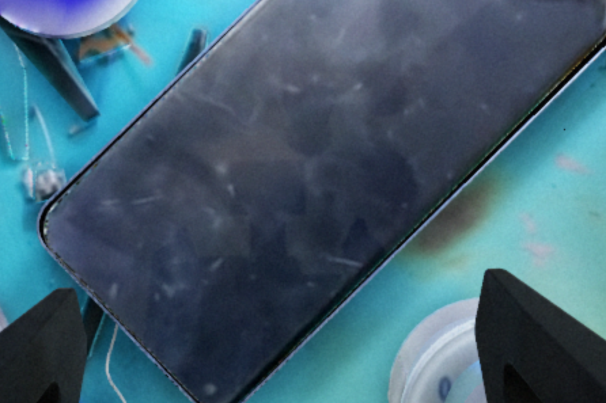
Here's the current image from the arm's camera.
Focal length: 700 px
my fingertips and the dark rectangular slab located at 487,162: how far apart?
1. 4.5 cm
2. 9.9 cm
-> 2
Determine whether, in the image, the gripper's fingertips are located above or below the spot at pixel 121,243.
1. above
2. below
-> 2
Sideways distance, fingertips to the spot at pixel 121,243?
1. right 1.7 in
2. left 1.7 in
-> 2
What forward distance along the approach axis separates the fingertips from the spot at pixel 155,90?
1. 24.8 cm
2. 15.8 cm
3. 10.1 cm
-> 3
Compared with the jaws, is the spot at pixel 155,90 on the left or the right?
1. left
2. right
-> 1
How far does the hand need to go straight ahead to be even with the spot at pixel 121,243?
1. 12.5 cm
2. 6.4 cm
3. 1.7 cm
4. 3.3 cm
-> 2
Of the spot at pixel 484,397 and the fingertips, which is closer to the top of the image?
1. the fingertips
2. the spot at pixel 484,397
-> 1
